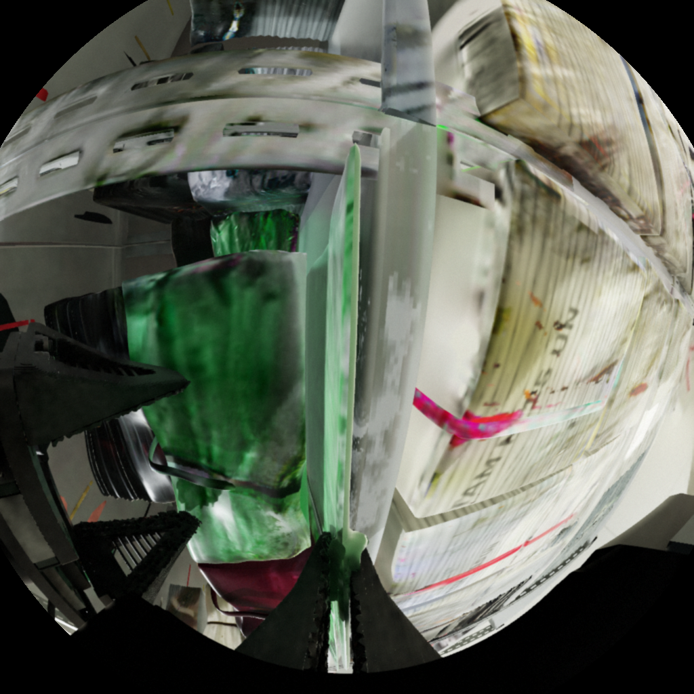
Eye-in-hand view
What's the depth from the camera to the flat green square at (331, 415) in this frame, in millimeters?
76 mm

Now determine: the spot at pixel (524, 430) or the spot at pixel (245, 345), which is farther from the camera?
the spot at pixel (524, 430)

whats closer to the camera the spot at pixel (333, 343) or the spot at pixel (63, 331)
the spot at pixel (333, 343)

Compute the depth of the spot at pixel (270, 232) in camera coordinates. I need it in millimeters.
348 mm

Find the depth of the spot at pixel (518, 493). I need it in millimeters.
195 mm

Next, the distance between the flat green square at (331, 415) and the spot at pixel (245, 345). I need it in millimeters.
64 mm

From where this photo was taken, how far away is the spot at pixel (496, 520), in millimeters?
196 mm

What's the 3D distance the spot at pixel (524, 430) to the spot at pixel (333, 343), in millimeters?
149 mm

